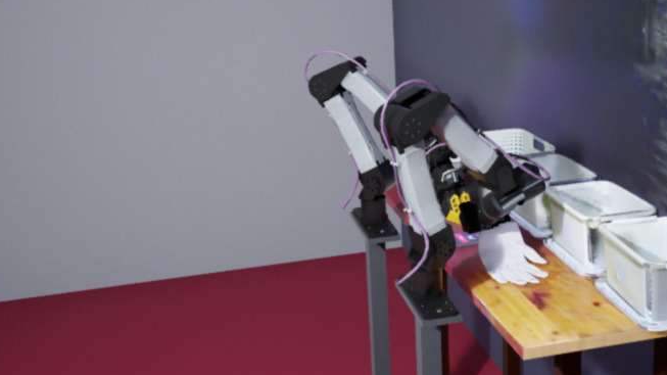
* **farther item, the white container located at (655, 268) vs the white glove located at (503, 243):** white glove
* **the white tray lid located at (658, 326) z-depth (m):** 1.75
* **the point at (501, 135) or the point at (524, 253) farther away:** point at (501, 135)
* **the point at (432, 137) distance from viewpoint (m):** 2.23
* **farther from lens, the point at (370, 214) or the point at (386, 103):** point at (370, 214)
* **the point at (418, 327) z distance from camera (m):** 1.92
